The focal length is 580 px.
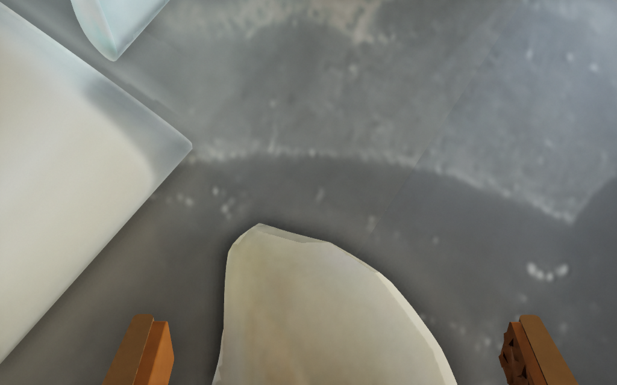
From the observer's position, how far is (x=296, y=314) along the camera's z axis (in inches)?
5.99

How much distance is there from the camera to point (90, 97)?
0.414ft

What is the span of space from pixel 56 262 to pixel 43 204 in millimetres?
19

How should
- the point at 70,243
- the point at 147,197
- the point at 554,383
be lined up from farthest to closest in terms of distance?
the point at 147,197 → the point at 70,243 → the point at 554,383

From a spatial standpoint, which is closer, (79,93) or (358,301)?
(79,93)

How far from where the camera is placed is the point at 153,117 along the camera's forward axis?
0.459ft

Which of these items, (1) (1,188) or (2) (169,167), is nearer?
(1) (1,188)

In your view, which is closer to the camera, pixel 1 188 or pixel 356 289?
pixel 1 188

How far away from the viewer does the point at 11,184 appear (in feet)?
0.402

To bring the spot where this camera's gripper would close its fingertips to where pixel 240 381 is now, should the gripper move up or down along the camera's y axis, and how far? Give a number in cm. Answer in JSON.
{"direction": "down", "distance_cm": 1.9}

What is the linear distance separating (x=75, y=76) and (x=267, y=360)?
8.3 centimetres

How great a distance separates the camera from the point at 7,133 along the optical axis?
11.8 cm

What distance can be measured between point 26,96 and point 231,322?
0.080m

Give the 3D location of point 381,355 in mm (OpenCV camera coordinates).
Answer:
(18, 41, 145)

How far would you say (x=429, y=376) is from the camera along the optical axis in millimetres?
146

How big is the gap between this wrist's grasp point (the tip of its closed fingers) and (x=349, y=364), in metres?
0.020

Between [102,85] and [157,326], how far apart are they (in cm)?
5.3

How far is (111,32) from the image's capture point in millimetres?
152

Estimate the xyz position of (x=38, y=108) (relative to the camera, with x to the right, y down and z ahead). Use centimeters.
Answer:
(-5.6, -1.7, 12.0)

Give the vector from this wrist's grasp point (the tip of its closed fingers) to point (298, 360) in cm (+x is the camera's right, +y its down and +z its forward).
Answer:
(-0.8, 1.0, 2.0)

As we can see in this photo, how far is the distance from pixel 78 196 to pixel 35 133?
0.063 feet

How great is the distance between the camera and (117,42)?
6.09 inches

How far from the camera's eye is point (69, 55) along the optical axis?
0.121 metres

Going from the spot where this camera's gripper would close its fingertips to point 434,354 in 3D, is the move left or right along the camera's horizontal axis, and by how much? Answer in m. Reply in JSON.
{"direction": "right", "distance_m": 0.026}

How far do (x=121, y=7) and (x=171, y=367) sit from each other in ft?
0.300

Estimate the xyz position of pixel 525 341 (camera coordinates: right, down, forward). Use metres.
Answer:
(0.044, 0.031, 0.119)

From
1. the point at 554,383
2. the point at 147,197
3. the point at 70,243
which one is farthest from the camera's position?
the point at 147,197
